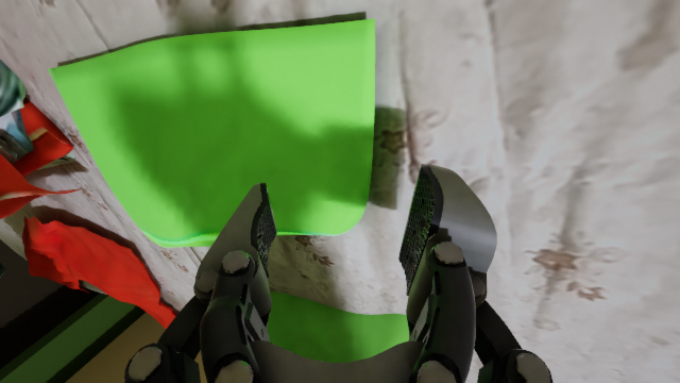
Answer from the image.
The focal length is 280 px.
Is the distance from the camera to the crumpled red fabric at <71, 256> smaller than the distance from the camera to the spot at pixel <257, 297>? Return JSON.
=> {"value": false}
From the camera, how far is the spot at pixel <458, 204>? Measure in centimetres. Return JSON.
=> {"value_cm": 9}
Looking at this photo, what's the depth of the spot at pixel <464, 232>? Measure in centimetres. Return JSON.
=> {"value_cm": 8}
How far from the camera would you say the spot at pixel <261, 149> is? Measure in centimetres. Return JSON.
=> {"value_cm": 17}
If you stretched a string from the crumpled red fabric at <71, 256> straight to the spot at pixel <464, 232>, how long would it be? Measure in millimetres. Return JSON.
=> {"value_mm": 580}
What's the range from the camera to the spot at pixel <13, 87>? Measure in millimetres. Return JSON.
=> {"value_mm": 247}
